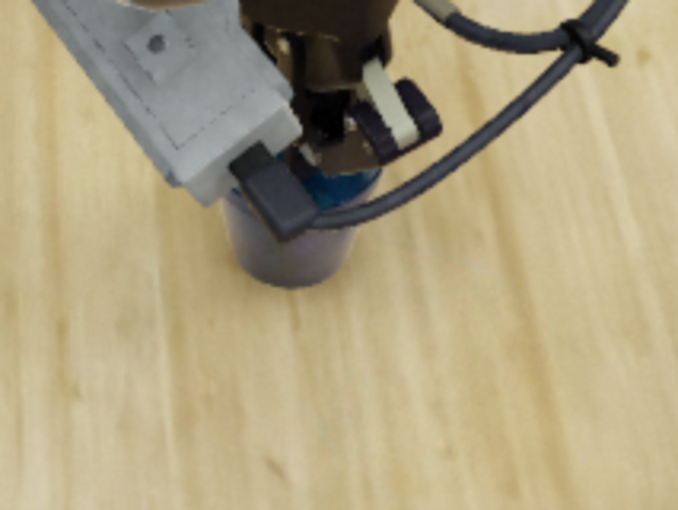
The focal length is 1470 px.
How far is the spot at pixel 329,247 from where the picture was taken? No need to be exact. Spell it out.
Sixty-two centimetres.
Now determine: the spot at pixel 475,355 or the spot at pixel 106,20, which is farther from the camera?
The spot at pixel 475,355.
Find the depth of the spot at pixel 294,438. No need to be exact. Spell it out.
Sixty-two centimetres.
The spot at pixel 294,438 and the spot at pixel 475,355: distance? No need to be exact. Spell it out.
Nine centimetres.
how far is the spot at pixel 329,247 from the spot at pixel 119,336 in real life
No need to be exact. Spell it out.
Ten centimetres.
